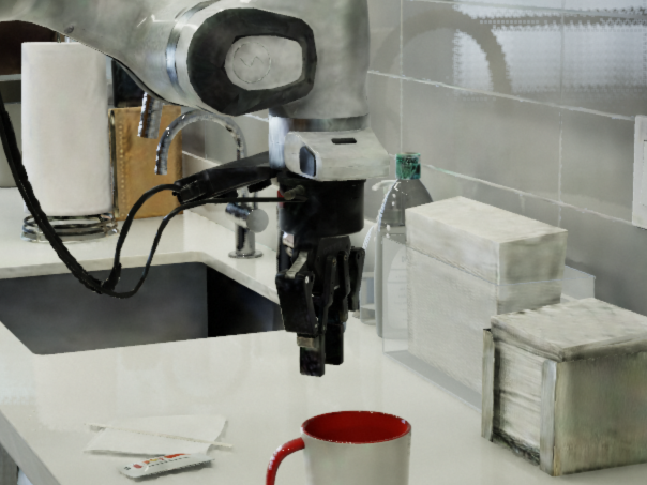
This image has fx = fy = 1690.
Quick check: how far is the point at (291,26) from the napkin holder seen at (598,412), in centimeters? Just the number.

48

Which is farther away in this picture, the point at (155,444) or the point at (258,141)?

point at (258,141)

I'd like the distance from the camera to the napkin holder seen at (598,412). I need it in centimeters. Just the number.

159

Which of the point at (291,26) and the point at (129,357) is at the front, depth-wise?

point at (291,26)

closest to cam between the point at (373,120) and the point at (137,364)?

point at (137,364)

